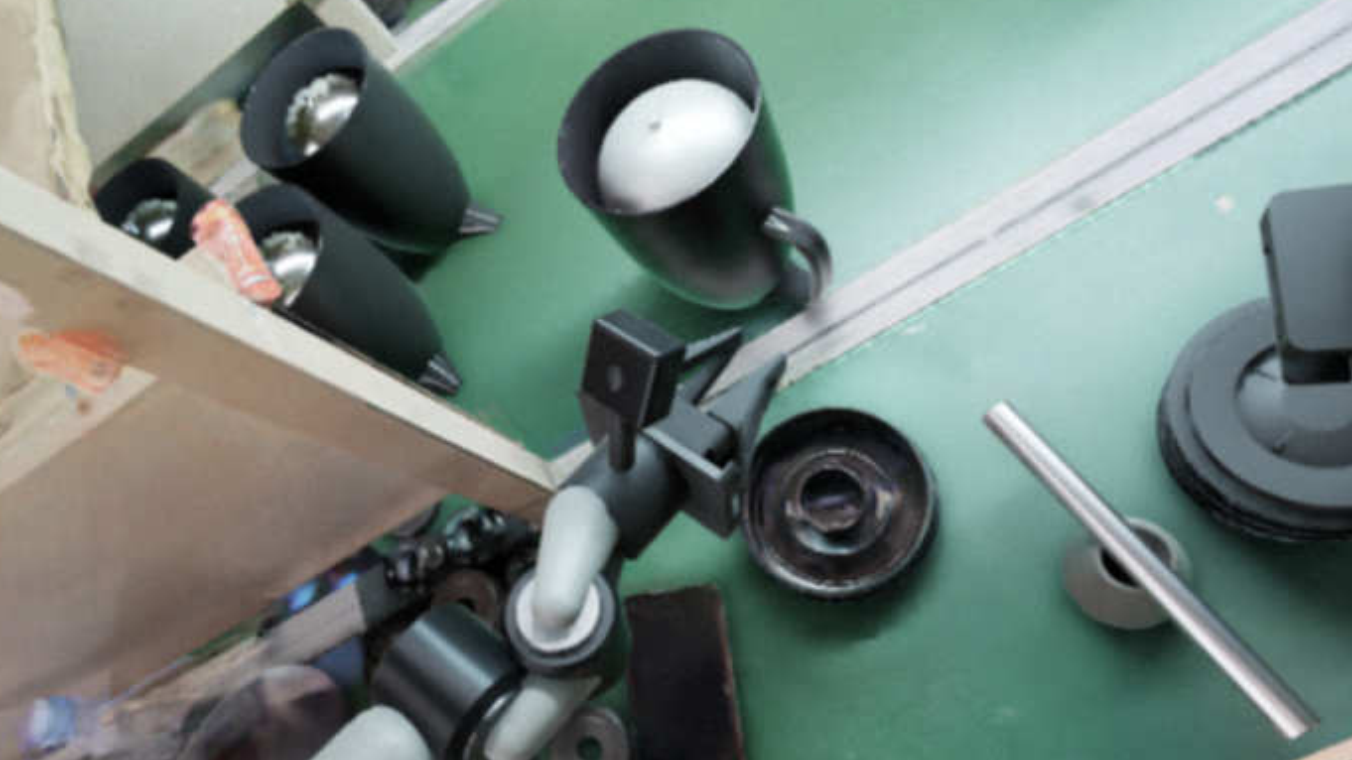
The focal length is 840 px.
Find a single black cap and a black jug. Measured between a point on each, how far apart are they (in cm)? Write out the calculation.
Single black cap: pixel (840, 536), depth ≈ 55.4 cm
Black jug: pixel (711, 137), depth ≈ 49.5 cm
Gap in the image plane ≈ 26.1 cm
Depth gap = 55.4 - 49.5 = 5.9 cm
Total distance = √(gap in the image plane² + depth gap²) = √(26.1² + 5.9²) = 26.8 cm
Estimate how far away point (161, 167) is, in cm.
72.9
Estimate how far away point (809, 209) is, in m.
0.648
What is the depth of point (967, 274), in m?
0.574
